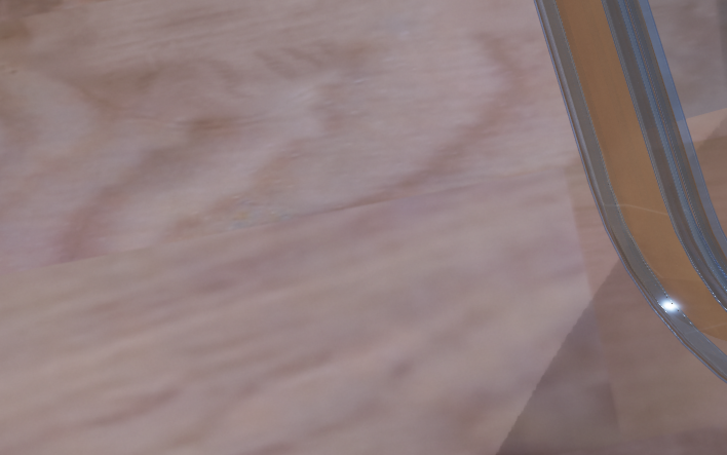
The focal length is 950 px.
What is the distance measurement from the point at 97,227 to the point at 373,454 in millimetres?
68

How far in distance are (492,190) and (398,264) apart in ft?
0.074

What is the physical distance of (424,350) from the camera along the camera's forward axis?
0.177m

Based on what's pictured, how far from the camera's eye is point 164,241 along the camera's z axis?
0.183m

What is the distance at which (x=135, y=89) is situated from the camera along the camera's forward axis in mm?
187

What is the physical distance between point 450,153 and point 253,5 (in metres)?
0.049

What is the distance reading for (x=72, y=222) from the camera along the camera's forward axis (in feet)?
0.604

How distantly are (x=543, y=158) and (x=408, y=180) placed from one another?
0.026 m

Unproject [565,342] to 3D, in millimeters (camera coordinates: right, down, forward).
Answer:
(37, 21, 176)

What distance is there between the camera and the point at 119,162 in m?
0.185

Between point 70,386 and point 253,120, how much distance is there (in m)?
0.061

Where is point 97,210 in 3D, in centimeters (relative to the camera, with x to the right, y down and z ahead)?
(-5.1, -0.3, 18.4)

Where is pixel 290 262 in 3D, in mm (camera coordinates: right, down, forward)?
(-14, 7, 181)

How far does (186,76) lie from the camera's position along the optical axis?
0.186m

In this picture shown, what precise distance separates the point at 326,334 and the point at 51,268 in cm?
5.4

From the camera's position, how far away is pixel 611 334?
176 mm

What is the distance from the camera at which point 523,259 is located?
178 millimetres

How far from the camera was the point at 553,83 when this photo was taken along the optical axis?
182 mm
